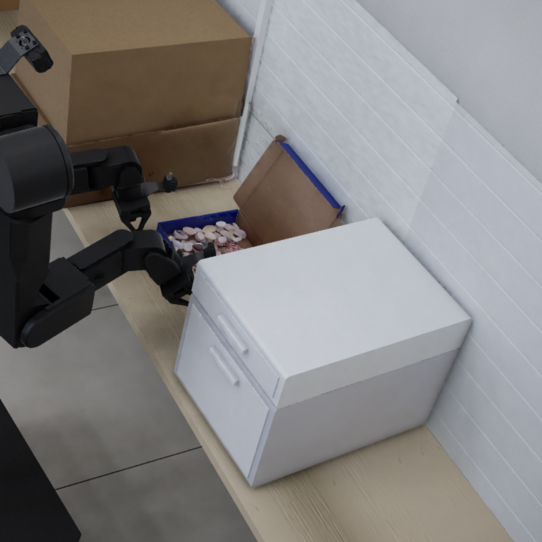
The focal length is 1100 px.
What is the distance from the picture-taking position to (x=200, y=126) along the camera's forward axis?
264.2 centimetres

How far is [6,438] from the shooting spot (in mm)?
2664

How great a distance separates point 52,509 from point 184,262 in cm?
72.1

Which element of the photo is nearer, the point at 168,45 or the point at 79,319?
the point at 79,319

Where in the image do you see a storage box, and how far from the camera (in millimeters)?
(310, 308), 2027 millimeters

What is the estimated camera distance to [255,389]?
6.506ft

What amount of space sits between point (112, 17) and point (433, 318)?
1034mm

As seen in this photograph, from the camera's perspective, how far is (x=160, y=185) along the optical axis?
2387mm

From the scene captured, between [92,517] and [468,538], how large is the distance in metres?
1.12

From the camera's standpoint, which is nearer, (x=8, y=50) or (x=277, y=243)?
(x=8, y=50)

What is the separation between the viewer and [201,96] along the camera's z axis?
2595 millimetres

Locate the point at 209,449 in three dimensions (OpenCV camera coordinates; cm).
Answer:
(-11.9, 34.7, 213.9)

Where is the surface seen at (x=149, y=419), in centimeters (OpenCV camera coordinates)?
(-34.7, 42.3, 312.7)

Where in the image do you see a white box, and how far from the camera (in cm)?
(259, 437), 200.4 cm

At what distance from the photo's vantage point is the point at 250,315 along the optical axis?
1979 millimetres

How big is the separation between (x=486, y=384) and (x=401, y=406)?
0.596 feet

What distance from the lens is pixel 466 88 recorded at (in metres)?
2.01

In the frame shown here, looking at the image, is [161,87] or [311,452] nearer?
[311,452]

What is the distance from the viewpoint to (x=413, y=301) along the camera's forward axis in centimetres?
210.3
